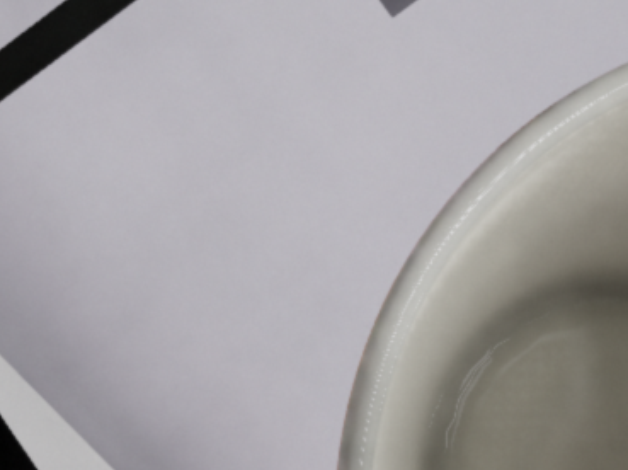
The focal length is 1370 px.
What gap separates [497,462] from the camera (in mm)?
201

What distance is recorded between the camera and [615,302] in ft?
0.669

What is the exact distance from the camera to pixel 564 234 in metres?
0.182

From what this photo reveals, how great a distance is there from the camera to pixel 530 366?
203mm

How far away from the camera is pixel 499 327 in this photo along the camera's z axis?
0.203 meters

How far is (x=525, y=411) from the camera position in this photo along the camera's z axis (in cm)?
20.2
